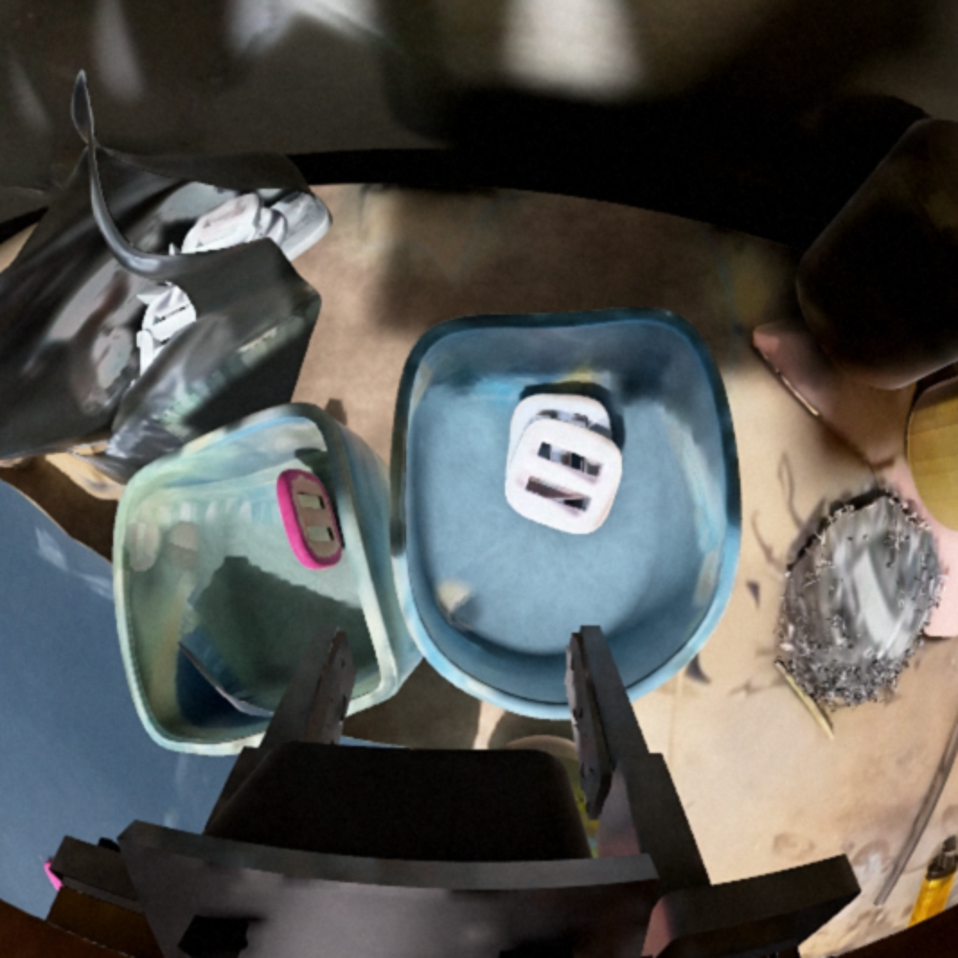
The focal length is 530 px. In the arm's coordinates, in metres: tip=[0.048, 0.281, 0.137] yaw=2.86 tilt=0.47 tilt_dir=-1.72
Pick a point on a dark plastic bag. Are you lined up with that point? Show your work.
Dark plastic bag: pixel (44, 319)
Going straight down, the gripper lands at: (485, 598)
Error right in the image ≈ -0.178 m
Error up in the image ≈ 0.118 m
Image right, in the arm's axes = (cos(yaw), sin(yaw)) = (cos(2.86), sin(2.86)) = (-0.961, 0.278)
Image up, in the arm's axes = (-sin(yaw), cos(yaw)) = (-0.278, -0.961)
Move = error right * image right + error up * image up = -0.178 * (-0.961, 0.278) + 0.118 * (-0.278, -0.961) = (0.138, -0.163) m
New position = tip + move = (0.048, 0.281) + (0.138, -0.163) = (0.186, 0.118) m
Length of the move = sqrt(0.138^2 + (-0.163)^2) = 0.214 m
Lined up (within 0.02 m)? 0.214 >= 0.02, so no
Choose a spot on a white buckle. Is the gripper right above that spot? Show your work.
White buckle: pixel (613, 464)
Going straight down, the gripper lands at: (485, 598)
Error right in the image ≈ 0.048 m
Error up in the image ≈ 0.052 m
Image right, in the arm's axes = (cos(yaw), sin(yaw)) = (cos(2.86), sin(2.86)) = (-0.961, 0.278)
Image up, in the arm's axes = (-sin(yaw), cos(yaw)) = (-0.278, -0.961)
Move = error right * image right + error up * image up = 0.048 * (-0.961, 0.278) + 0.052 * (-0.278, -0.961) = (-0.061, -0.037) m
New position = tip + move = (0.048, 0.281) + (-0.061, -0.037) = (-0.013, 0.244) m
Length of the move = sqrt((-0.061)^2 + (-0.037)^2) = 0.071 m
Lined up (within 0.02 m)? 0.071 >= 0.02, so no
